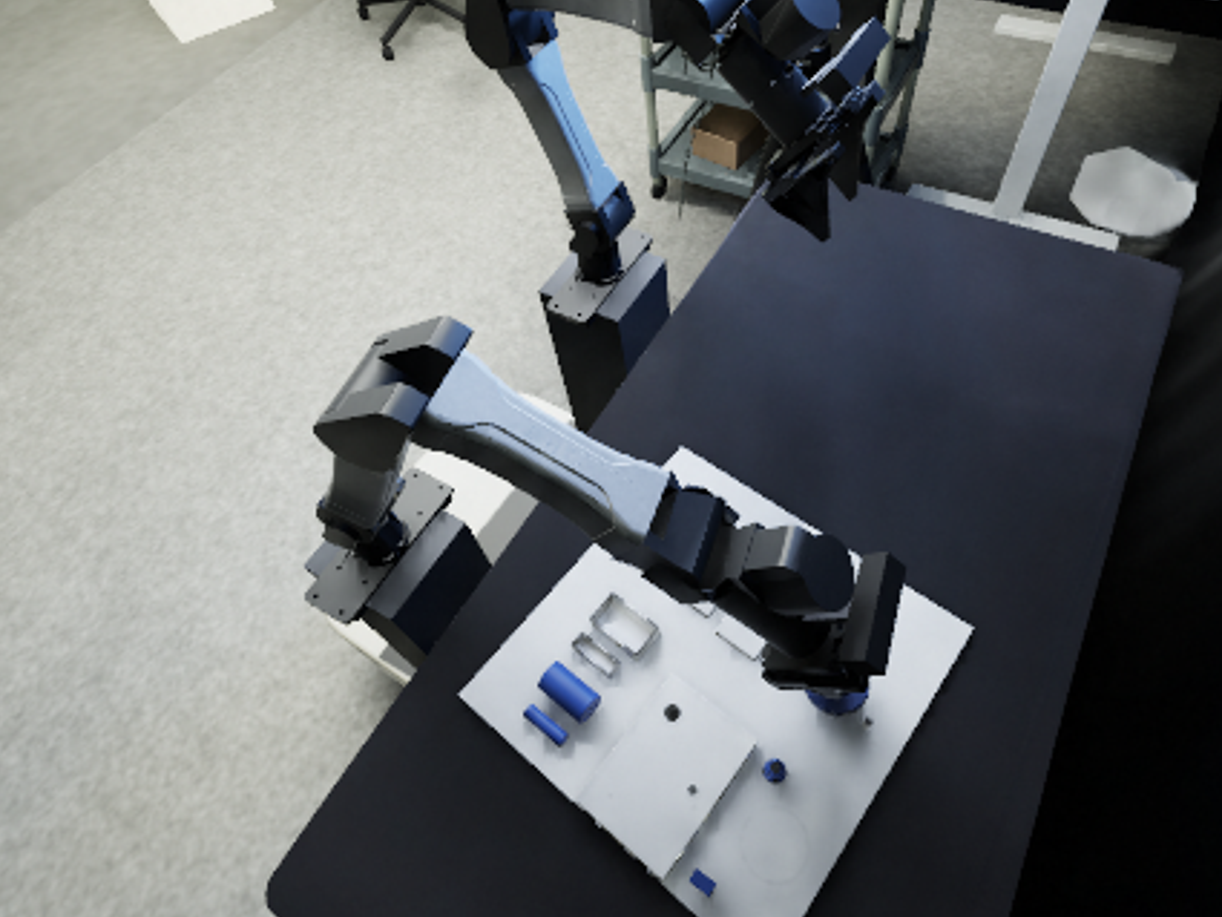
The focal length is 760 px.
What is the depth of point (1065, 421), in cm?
92.7
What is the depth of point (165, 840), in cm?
154.1
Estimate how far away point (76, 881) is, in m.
1.513
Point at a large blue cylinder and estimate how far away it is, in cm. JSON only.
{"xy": [585, 705], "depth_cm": 74.2}
